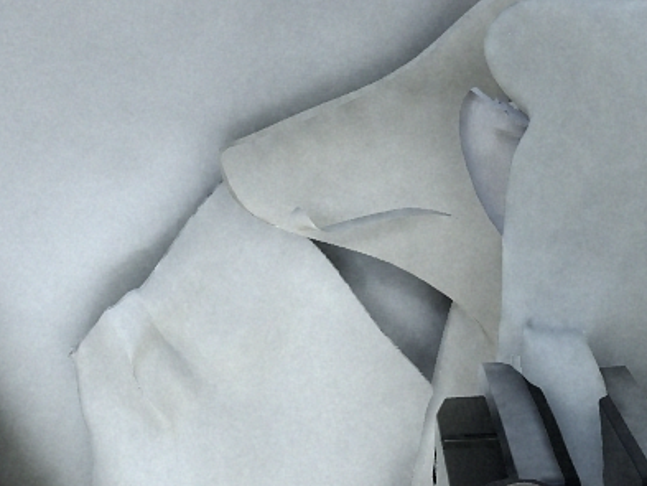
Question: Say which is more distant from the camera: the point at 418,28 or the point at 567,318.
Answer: The point at 418,28 is deeper.

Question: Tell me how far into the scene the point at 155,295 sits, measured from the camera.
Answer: That's 8.4 in.

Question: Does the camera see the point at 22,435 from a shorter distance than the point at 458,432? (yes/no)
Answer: No

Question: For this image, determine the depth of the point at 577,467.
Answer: Maybe 5.8 in.

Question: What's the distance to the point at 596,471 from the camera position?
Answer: It's 5.8 in away.

